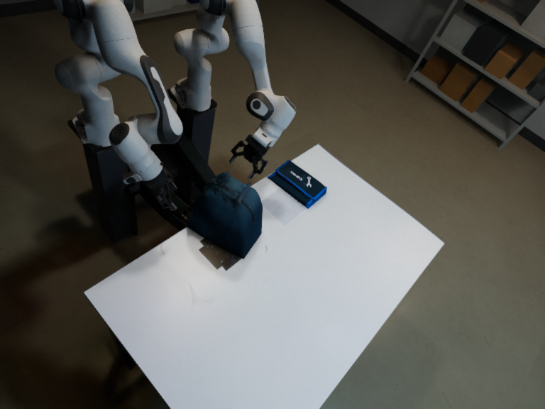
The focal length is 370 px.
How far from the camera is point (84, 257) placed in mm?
2033

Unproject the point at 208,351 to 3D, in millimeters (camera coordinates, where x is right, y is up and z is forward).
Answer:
(-206, -477, 1184)

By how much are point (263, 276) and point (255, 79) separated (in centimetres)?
75.8

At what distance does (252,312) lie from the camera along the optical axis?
1298mm

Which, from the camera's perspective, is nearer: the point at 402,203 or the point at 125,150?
the point at 125,150

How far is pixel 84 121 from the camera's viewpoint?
1504mm

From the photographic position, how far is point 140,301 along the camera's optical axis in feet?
4.03

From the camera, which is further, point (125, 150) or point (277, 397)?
point (277, 397)

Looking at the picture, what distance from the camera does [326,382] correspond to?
3.981 feet

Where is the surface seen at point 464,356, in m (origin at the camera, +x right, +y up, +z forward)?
(1.168, -0.922, 2.224)

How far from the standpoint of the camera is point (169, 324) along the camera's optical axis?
120.5 centimetres

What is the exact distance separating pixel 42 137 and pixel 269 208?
5.960 feet

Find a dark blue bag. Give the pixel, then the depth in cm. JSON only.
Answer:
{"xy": [217, 216], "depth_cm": 127.1}

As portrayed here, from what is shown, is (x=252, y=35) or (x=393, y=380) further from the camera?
(x=393, y=380)

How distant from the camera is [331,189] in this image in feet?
5.76

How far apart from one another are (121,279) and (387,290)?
101.9 cm

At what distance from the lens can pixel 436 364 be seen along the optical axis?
2.15 metres

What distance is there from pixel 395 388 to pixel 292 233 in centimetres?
116.2
